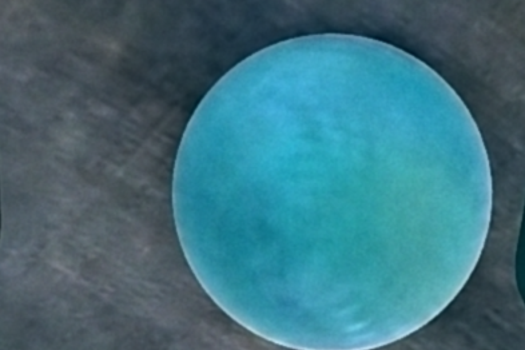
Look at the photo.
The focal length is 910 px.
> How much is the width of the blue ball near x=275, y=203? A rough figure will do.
6 cm
